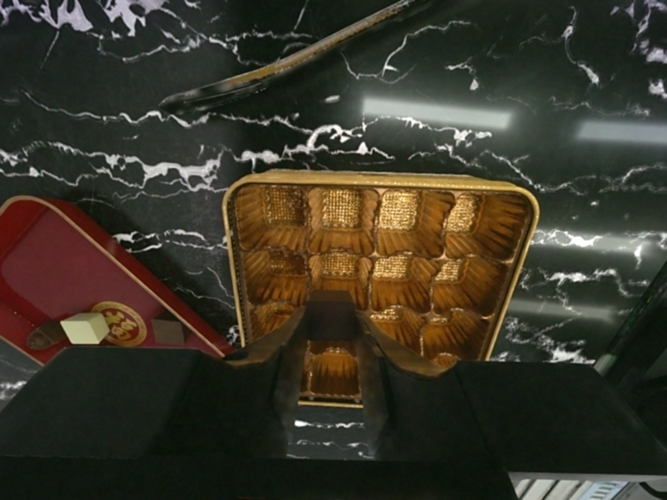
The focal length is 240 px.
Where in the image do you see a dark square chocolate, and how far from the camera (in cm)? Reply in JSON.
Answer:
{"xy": [327, 309], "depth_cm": 13.7}

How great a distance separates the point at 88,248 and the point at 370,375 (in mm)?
269

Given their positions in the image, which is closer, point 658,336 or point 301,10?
point 301,10

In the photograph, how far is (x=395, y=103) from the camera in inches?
6.71

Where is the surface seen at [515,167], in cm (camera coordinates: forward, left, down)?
(18.3, -13.6, -6.2)

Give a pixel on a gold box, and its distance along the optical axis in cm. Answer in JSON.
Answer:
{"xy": [365, 180], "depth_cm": 13.6}

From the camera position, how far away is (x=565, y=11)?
14.9 centimetres

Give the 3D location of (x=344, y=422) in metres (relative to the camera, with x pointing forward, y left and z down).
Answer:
(0.299, -0.013, 0.211)

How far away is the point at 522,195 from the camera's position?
0.137 meters

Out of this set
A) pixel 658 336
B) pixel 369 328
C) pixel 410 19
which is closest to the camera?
pixel 369 328

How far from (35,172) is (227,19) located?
0.198 meters

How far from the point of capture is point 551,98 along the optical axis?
0.166 metres

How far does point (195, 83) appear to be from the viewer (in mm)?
171

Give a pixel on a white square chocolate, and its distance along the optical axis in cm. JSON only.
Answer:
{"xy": [94, 325], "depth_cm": 23.6}

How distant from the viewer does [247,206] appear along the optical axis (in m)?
0.160

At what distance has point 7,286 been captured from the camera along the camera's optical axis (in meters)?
0.237

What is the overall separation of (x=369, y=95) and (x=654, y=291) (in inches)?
11.70

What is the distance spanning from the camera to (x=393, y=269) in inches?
8.11

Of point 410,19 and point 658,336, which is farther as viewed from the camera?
point 658,336

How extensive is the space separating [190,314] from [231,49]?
0.719 feet
